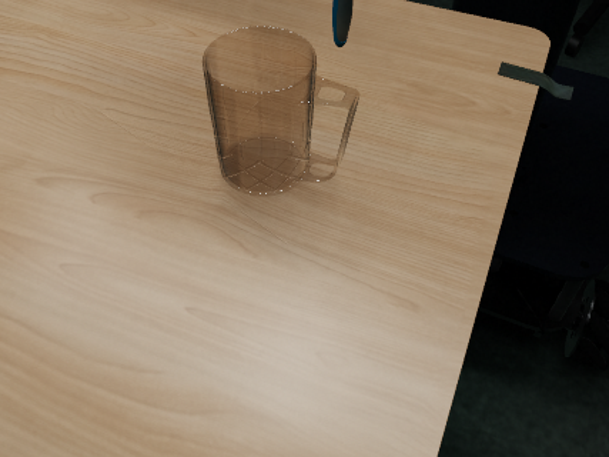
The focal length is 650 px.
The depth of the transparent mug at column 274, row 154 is 17.9 inches.
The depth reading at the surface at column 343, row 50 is 24.1 inches.
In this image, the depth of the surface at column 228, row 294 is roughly 17.0 inches.
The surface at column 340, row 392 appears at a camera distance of 15.2 inches.
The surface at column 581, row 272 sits 35.8 inches from the camera.
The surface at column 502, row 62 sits 23.7 inches from the camera.
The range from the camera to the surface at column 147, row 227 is 18.4 inches.
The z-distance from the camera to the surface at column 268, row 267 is 17.6 inches.
